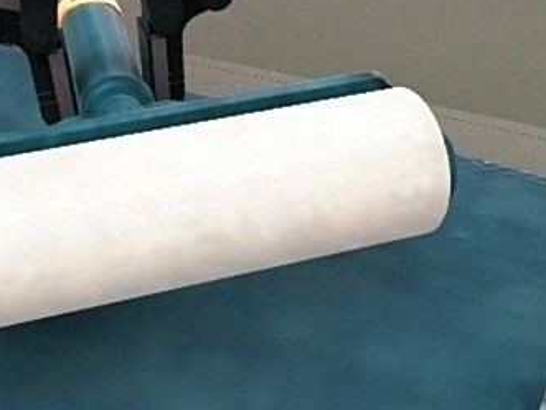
est. distance the lint roller at pixel (353, 180) to point (60, 53): 11 cm
point (30, 147) vs point (60, 53) closest: point (30, 147)
lens-to-point (167, 79) distance: 24 cm
